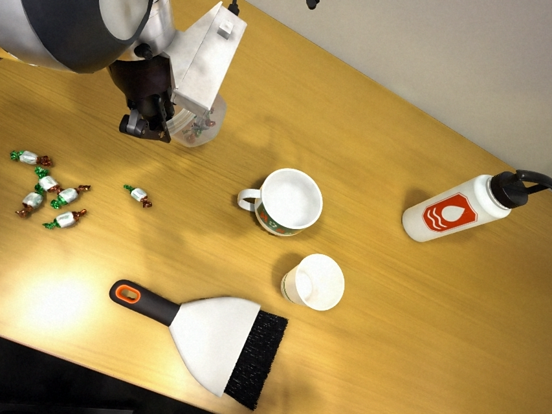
The white bottle @ (438, 222) vs the brush @ (229, 326), which is nearer the lens?
(1) the brush
(2) the white bottle
(1)
Find the distance between the mug @ (284, 202) and the camera.
(1) 97 centimetres
(2) 59 centimetres
(3) 22 centimetres
(4) 36 centimetres
(2)
I need to know: is the wrapped sweet @ (35, 200) nearer the camera than point (473, 196) is?
(1) No
(2) Yes
(2)
Who's closer to the camera, point (110, 323) or point (408, 288)?
(1) point (408, 288)
(2) point (110, 323)
(2)
So how far away from us is the white paper cup @ (310, 283) in this picture?
(1) 82 centimetres
(2) 54 centimetres
(2)
Which has the larger depth value, point (250, 260) or point (115, 409)?
(1) point (115, 409)
(2) point (250, 260)
(1)
